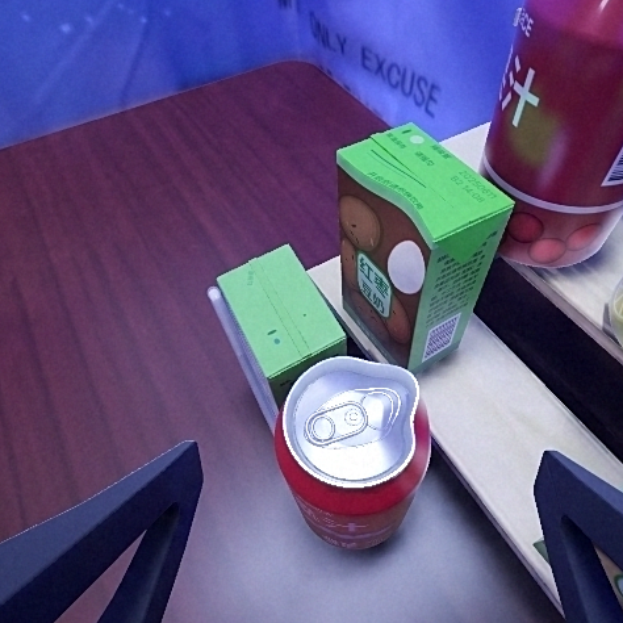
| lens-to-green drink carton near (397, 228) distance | 6.7 inches |
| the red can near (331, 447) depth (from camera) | 6.3 inches |
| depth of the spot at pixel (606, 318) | 7.1 inches |
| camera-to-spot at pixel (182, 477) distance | 4.0 inches |
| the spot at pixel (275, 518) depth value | 9.9 inches |
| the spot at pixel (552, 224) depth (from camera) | 6.7 inches |
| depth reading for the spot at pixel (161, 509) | 3.7 inches |
